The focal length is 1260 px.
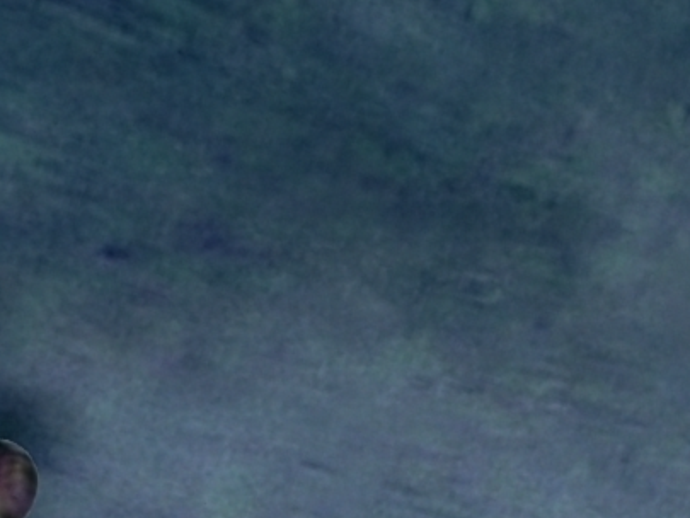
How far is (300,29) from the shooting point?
19.9 centimetres

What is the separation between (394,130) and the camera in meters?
0.204

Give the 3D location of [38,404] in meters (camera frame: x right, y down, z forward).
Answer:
(-0.051, 0.024, 0.215)

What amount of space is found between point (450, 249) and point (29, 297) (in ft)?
0.227

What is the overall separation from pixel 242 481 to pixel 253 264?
0.039m

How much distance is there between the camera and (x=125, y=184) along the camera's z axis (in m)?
0.206

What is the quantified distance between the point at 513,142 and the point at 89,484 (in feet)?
0.304

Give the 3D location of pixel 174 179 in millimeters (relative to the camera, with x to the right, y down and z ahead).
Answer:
(-27, -13, 205)

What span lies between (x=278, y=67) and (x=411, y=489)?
3.03 inches

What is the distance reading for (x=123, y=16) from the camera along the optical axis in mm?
198

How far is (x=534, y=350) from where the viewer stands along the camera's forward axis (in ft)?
0.704

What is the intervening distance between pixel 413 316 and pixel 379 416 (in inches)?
0.75

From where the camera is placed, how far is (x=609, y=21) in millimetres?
200

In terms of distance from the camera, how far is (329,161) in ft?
0.673

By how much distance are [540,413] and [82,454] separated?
0.258 ft

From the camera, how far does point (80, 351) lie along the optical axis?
213 mm

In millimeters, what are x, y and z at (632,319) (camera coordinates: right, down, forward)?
(50, 10, 213)

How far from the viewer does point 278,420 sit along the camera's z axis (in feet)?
0.712
